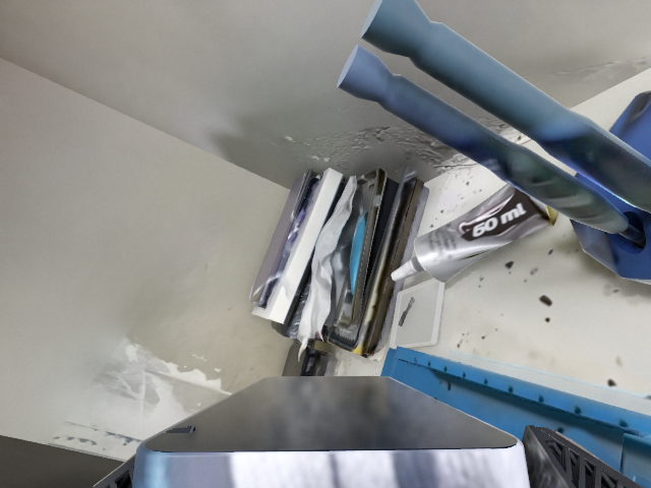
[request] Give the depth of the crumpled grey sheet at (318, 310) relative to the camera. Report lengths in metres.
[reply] Around 0.291 meters.
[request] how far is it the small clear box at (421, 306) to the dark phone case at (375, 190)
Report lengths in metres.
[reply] Close to 0.095 meters.
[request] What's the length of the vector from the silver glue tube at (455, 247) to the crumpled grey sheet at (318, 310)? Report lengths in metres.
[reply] About 0.124 meters apart.
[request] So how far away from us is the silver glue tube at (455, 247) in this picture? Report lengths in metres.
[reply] Approximately 0.216 meters.
